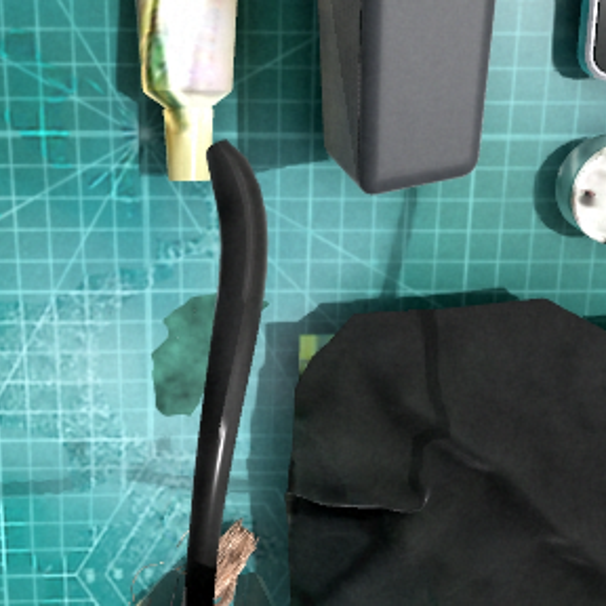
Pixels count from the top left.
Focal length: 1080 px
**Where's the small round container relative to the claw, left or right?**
right

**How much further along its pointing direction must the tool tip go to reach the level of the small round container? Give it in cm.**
approx. 19.5 centimeters

